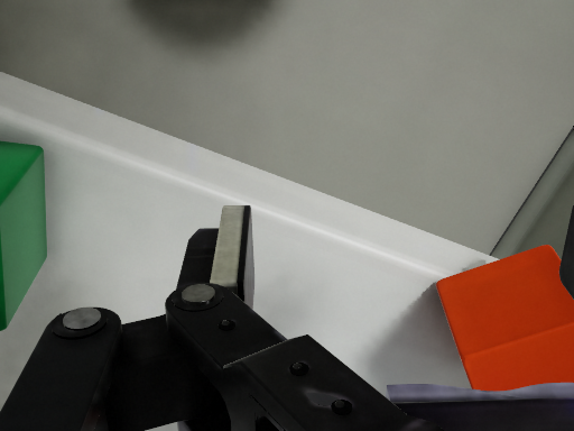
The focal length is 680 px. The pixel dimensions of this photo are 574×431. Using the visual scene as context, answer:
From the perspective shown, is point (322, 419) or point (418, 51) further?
point (418, 51)

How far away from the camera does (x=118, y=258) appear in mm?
276

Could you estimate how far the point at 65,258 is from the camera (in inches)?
10.86

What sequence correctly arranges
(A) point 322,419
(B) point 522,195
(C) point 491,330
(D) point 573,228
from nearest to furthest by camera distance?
(A) point 322,419, (D) point 573,228, (C) point 491,330, (B) point 522,195

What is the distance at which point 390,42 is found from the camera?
0.433m

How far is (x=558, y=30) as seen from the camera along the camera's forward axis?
430 mm

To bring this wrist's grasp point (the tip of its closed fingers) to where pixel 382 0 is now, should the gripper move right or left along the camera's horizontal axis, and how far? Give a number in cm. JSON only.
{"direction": "right", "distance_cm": 3.1}

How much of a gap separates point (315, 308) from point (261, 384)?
202 mm

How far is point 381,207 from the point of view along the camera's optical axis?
1.605 ft

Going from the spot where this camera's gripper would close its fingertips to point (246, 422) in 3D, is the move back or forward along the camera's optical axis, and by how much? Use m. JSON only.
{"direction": "back", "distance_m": 0.073}

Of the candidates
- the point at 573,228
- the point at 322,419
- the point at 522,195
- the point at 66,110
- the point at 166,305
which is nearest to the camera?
the point at 322,419

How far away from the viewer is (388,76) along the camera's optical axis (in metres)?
0.443

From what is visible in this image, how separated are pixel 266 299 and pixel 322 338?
32 mm

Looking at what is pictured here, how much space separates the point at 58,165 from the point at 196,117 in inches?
8.15

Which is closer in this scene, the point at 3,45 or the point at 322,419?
the point at 322,419

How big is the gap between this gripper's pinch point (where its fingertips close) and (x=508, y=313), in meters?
0.102

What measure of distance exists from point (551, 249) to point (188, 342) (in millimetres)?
203

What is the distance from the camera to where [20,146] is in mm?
248

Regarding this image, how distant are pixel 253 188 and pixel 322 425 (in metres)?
0.200

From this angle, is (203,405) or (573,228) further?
(573,228)

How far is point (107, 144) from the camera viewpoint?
0.257 metres

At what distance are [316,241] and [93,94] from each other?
0.242 m

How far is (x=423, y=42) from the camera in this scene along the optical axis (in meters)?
0.433

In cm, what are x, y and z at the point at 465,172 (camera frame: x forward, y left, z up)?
(47.6, -12.6, 3.0)

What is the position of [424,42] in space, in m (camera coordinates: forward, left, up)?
(0.433, -0.088, 0.111)

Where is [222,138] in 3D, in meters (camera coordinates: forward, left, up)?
(0.464, 0.044, 0.053)

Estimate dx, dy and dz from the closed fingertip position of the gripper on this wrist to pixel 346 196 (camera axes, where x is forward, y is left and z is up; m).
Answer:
(0.318, -0.014, 0.016)
